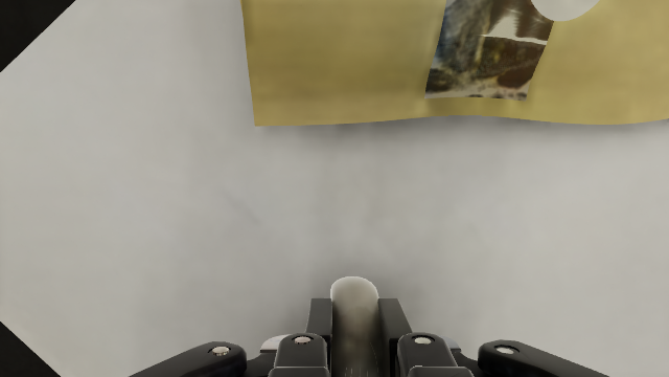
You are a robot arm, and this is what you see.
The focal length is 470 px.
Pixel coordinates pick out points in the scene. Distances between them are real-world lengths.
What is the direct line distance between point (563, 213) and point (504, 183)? About 0.030 metres
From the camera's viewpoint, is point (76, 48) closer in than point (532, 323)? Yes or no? Yes
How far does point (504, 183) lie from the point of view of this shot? About 0.197 metres
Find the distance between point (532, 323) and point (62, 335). About 0.220 metres
